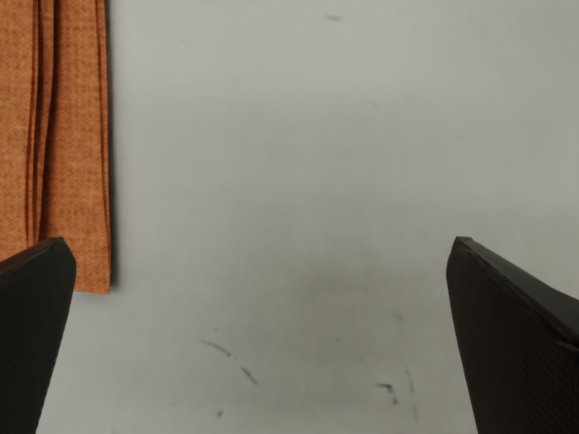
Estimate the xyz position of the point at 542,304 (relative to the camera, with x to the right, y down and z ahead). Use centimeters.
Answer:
(4.0, 1.4, 10.2)

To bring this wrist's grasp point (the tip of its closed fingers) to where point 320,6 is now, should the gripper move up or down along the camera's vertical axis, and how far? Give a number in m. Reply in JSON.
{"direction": "up", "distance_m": 0.089}

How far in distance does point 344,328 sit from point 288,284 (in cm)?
3.5

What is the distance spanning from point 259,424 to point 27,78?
0.640ft

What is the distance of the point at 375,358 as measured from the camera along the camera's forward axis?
0.32m

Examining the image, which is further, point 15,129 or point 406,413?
point 406,413

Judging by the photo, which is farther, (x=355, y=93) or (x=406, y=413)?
(x=406, y=413)

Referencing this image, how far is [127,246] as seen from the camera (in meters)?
0.30

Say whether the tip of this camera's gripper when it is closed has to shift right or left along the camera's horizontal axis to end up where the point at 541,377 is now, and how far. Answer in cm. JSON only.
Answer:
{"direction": "right", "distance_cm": 4.5}

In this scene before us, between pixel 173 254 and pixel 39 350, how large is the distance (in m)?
0.17

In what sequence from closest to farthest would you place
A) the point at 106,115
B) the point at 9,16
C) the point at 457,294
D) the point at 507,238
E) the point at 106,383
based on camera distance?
the point at 457,294 → the point at 9,16 → the point at 106,115 → the point at 507,238 → the point at 106,383

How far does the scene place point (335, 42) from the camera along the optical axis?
0.904 feet

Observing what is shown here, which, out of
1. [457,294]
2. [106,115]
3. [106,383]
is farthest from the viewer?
[106,383]

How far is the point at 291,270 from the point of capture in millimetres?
304

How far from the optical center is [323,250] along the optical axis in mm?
301

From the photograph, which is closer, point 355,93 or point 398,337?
point 355,93

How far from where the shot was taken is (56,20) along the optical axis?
0.869 ft

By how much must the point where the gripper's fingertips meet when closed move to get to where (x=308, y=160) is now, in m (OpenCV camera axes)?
(0.015, -0.026, 0.145)

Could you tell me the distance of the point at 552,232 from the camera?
11.75 inches

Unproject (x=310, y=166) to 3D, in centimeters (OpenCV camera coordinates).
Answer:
(0.9, -2.3, 29.0)

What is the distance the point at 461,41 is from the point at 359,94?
4.8cm

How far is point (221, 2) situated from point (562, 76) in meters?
0.15

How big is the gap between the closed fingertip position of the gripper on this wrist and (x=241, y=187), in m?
0.15

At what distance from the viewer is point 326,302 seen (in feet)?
1.01

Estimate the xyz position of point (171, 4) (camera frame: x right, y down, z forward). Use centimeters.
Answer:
(-4.9, -8.9, 27.1)

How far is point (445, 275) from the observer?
0.998 feet

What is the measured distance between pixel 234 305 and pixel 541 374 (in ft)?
0.72
